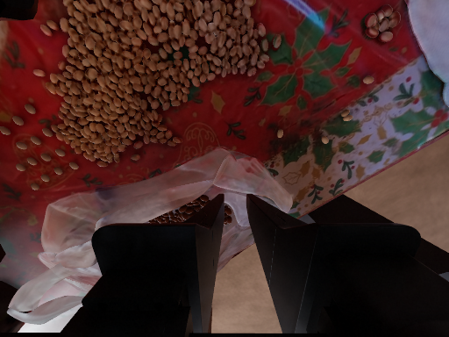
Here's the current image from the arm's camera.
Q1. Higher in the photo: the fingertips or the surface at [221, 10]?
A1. the surface at [221, 10]

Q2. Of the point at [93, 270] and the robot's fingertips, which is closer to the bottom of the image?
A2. the point at [93, 270]

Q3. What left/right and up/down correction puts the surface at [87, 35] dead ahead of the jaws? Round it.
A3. 5 inches to the left; 5 inches up

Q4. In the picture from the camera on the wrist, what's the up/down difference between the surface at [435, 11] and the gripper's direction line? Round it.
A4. 6 inches up

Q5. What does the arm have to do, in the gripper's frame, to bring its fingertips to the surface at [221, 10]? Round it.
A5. 0 inches to the left; 6 inches up; 2 inches forward

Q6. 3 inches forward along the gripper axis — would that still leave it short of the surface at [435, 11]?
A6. no

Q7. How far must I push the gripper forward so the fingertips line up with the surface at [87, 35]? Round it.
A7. about 2 inches

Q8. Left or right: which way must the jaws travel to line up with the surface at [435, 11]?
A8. right

